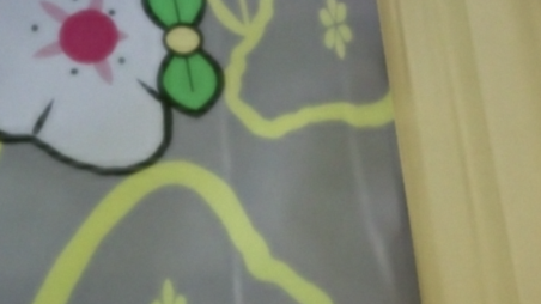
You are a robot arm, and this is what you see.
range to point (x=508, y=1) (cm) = 13.4
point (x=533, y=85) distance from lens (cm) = 12.4
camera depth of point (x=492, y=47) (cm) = 14.4
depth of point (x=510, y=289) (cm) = 14.1
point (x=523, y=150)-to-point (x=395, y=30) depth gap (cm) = 10.5
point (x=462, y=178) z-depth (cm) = 17.0
